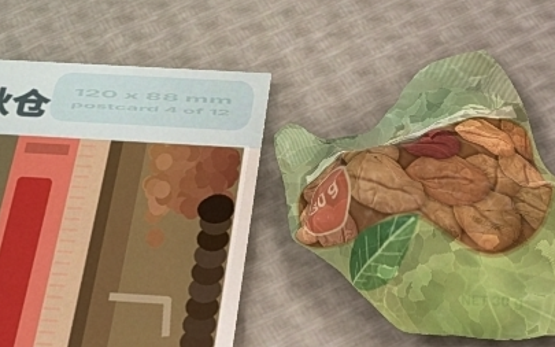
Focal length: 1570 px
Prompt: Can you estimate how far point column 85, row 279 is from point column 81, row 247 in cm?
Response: Approximately 1.0 cm.

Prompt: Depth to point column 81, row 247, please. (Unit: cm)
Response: Roughly 42.1 cm.

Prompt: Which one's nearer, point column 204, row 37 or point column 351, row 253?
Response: That's point column 351, row 253.

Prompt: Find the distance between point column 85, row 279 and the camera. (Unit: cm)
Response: Depth: 41.5 cm.

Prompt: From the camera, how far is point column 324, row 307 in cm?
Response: It's roughly 41.0 cm from the lens.

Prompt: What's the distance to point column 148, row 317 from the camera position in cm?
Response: The camera is 40.7 cm from point column 148, row 317.

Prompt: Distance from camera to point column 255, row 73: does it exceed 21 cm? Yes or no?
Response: yes

